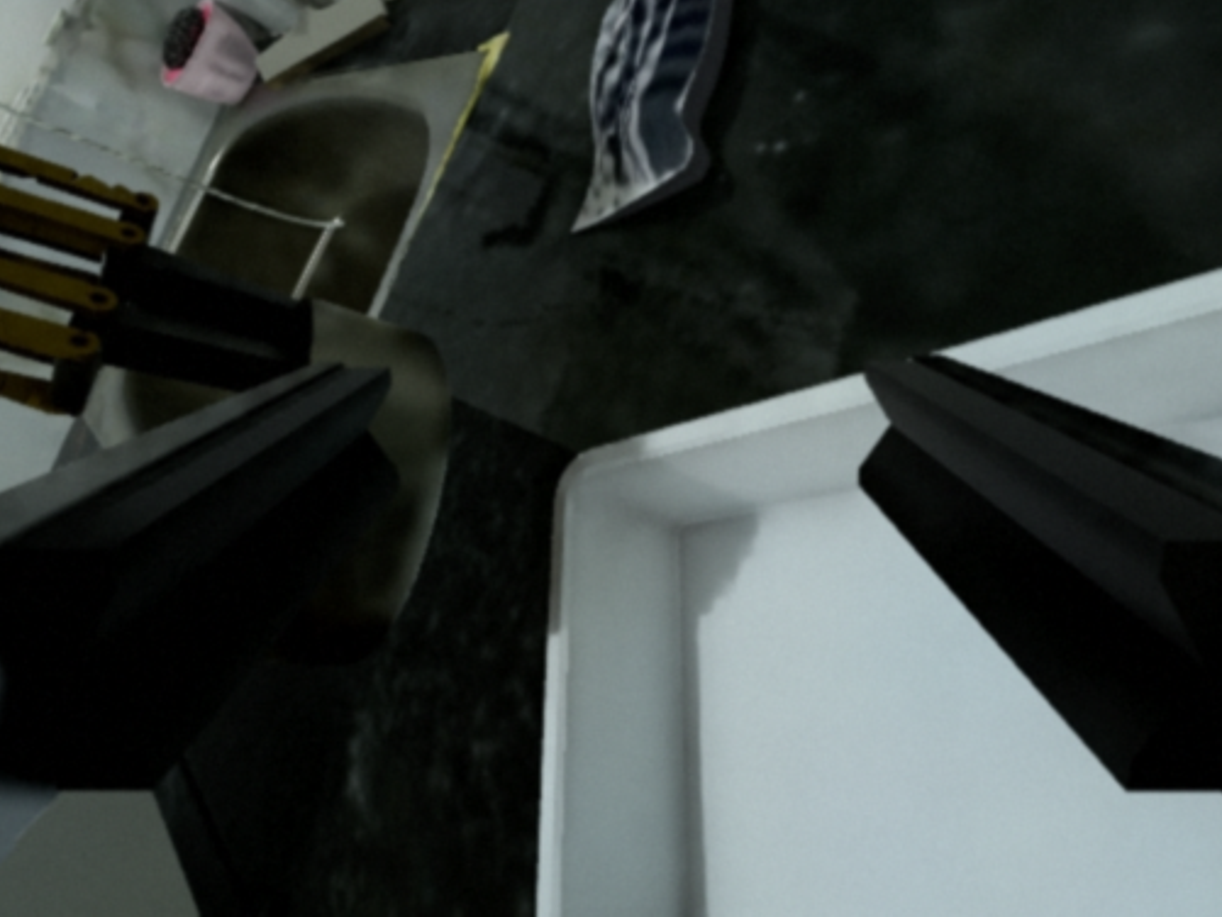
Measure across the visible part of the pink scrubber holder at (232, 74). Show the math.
Real size ~ 10.0 cm
Edges: (196, 97), (236, 22)
Apparent size = sqrt((236 - 196)**2 + (97 - 22)**2) = 85 px
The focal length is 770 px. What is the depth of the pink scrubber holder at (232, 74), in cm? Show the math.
Distance from the camera = focal length * real size / apparent size = 770 * 10.0 / 85 = 90.6 cm
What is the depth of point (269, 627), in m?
0.08
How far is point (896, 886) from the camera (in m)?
0.21
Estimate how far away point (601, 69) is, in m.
0.42
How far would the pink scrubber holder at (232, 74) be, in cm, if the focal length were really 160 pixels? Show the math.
Distance from the camera = focal length * real size / apparent size = 160 * 10.0 / 85 = 18.8 cm
